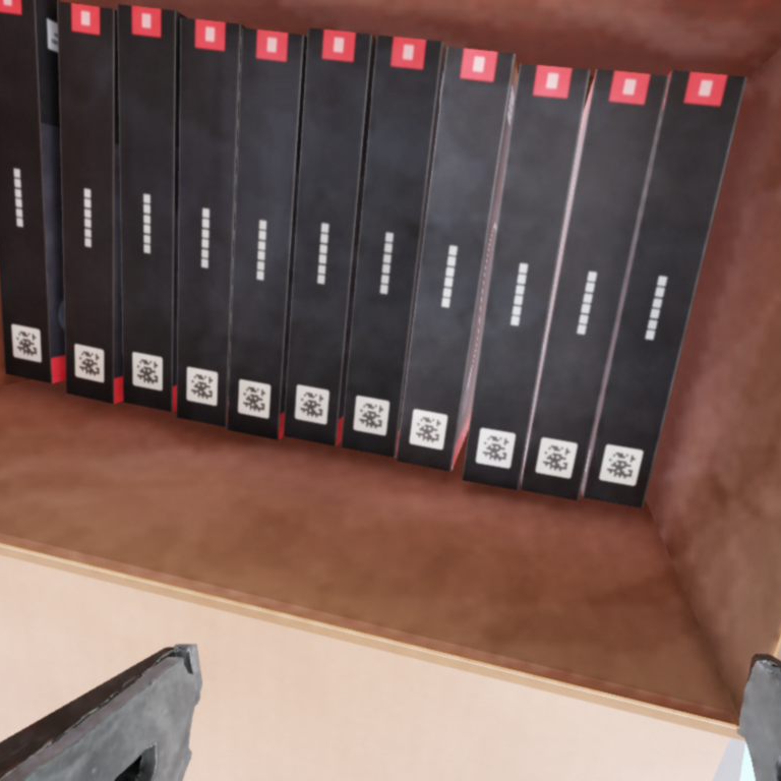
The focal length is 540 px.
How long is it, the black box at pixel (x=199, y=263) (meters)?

0.180 meters

